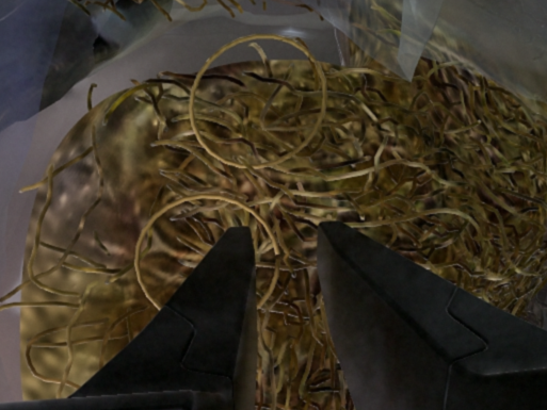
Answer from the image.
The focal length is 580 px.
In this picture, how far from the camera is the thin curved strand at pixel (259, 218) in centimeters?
12.5 cm
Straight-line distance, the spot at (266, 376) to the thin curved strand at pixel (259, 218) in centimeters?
3.8 cm
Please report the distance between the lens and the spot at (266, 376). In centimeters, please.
13.6 cm
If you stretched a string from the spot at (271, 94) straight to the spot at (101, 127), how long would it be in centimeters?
4.0 cm
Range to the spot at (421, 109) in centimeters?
14.0 cm
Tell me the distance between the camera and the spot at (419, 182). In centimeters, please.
13.3 cm
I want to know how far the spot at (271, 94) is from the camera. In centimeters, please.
13.2 cm
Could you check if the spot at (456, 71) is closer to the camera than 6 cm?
no
